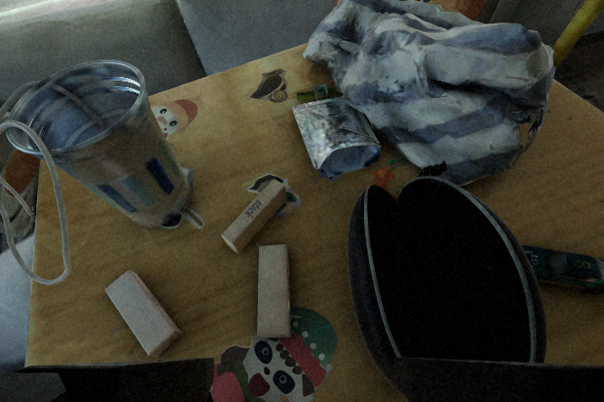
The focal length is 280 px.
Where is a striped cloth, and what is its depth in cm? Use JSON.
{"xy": [400, 83], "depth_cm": 27.8}
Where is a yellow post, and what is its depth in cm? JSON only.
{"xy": [592, 1], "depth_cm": 98.8}
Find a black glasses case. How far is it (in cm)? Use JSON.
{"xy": [487, 298], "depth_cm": 20.0}
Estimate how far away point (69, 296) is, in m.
0.27
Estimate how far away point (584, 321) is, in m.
0.21
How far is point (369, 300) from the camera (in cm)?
17.7
